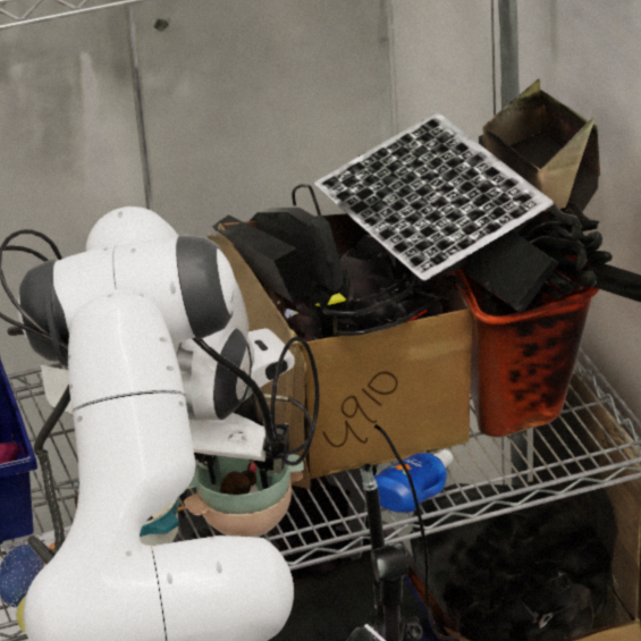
Compute the depth of the checkerboard panel located at (422, 202) in camera coordinates. That's 329 centimetres.
Range to the peach bowl located at (251, 528)? It's roughly 317 centimetres from the lens.
Give the 3D distance separating the peach bowl located at (251, 528) and the checkerboard panel located at (422, 202). Just about 48 centimetres.
In terms of distance from the camera, does the spot at (463, 477) exceed the spot at (492, 387)? (Y/N) Y
How far does the spot at (505, 337) sit from the spot at (499, 354)? They're about 3 centimetres apart.
Depth of the spot at (277, 288) from the viewer? That's 329 centimetres.
